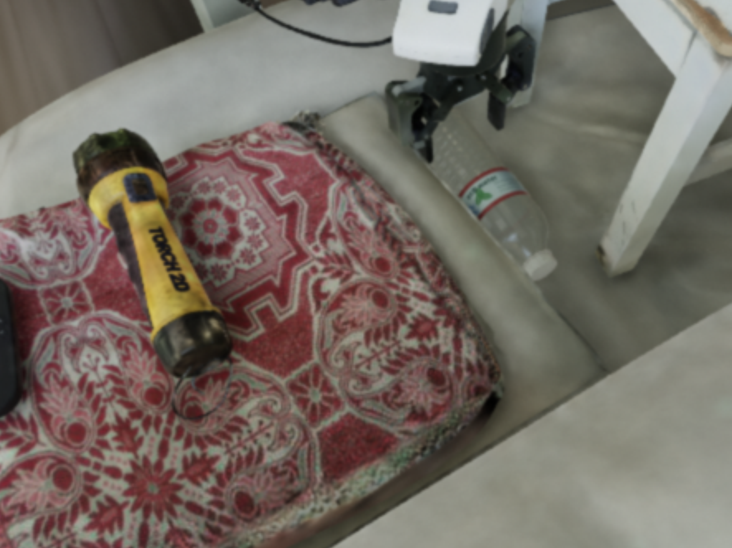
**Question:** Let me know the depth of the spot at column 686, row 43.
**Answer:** Approx. 39.3 cm

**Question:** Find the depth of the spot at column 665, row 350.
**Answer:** Approx. 29.0 cm

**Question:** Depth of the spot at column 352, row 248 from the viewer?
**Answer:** Approx. 51.6 cm

